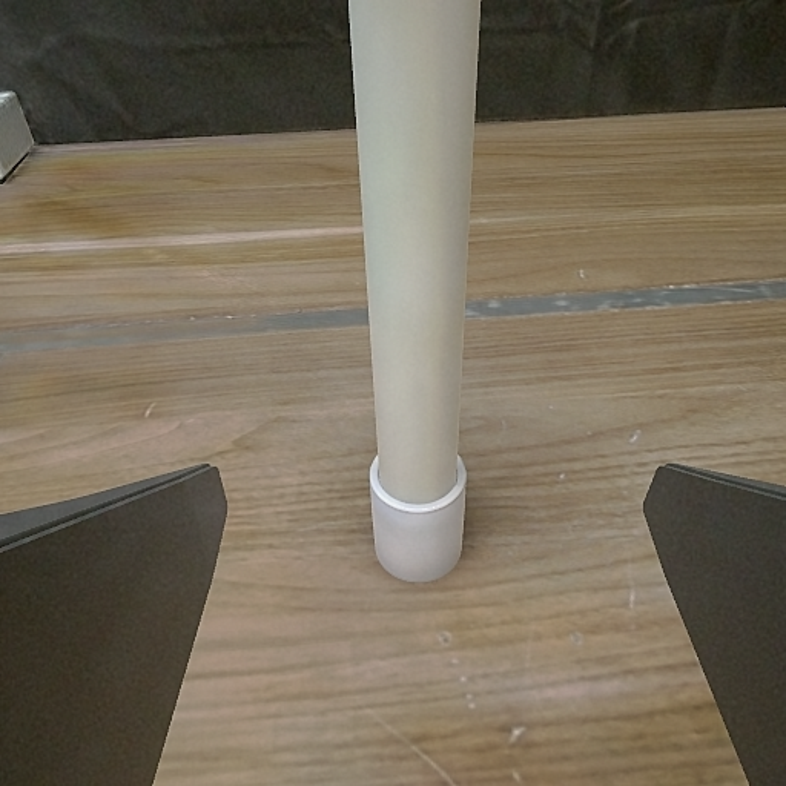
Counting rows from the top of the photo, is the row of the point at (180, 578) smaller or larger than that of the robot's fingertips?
Larger
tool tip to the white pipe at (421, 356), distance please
Around 2.8 inches
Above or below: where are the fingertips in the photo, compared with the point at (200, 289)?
Below
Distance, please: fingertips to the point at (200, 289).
Around 12.6 inches
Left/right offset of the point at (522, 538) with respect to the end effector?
Right by 1.7 inches
